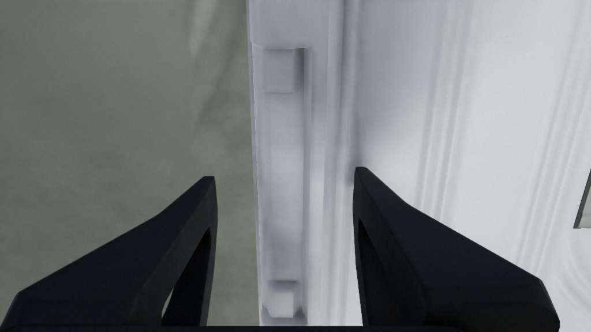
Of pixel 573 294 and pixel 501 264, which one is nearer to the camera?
pixel 501 264

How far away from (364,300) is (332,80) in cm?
5.3

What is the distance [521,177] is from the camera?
6.82 inches

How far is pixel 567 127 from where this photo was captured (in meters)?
0.164

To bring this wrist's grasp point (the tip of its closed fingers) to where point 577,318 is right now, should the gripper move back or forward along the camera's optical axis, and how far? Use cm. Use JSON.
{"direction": "forward", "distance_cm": 3.2}

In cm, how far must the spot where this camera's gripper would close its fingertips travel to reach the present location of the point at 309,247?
1.9

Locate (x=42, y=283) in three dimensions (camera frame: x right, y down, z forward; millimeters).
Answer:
(-40, 19, 101)

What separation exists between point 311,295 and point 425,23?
0.280 feet

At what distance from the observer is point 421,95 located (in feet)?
0.526

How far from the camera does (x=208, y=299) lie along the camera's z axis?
159 mm

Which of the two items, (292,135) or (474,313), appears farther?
(292,135)

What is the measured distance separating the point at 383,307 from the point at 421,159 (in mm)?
44

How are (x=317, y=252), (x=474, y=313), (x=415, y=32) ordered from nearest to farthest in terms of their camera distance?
1. (x=474, y=313)
2. (x=415, y=32)
3. (x=317, y=252)

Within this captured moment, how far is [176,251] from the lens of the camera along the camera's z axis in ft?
0.402

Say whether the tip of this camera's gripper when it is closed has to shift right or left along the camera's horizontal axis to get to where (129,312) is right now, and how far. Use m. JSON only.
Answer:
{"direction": "left", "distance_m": 0.022}

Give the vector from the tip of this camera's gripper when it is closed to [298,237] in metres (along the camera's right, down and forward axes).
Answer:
(0.004, 0.014, 0.011)

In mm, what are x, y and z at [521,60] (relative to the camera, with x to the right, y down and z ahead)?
(56, -26, 155)

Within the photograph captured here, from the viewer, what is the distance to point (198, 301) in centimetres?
15.1

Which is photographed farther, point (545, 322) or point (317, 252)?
point (317, 252)

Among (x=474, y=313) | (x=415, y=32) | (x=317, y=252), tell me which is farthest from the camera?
(x=317, y=252)

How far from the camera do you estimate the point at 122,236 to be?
0.122 metres

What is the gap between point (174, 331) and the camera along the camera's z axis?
0.296 ft

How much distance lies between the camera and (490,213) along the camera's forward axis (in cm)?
18.0

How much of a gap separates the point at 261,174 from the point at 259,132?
0.013 meters

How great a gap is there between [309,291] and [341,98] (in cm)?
6.0

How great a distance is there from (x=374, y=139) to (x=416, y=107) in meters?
0.014

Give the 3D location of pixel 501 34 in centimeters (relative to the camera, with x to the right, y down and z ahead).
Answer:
(5.0, -3.2, 15.1)
